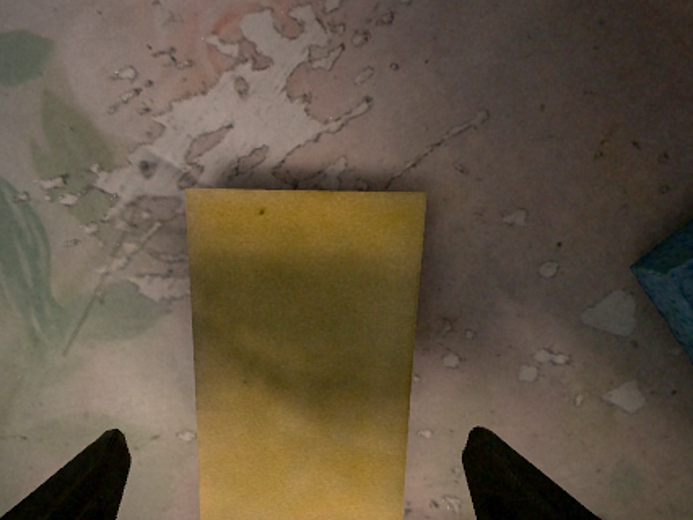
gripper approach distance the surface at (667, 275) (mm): 33
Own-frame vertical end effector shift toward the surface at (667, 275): up
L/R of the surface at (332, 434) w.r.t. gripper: right
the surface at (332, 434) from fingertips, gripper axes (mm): right 11; down 13; forward 13
